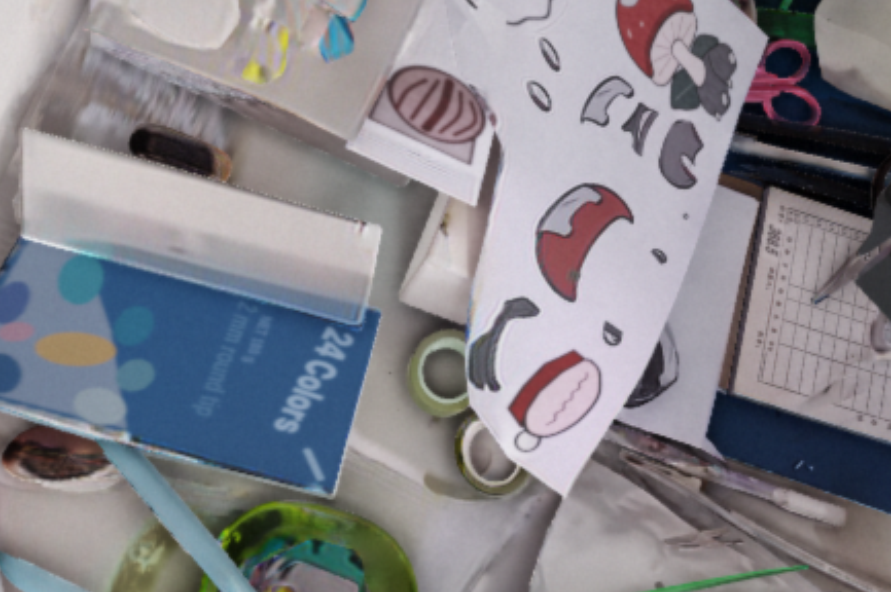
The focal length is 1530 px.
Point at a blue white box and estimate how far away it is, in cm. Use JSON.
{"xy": [73, 181], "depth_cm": 72.9}
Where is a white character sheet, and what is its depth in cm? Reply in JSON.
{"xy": [606, 173], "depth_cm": 76.8}
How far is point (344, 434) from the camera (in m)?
0.74
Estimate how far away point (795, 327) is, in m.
0.84
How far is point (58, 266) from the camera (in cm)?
72.0
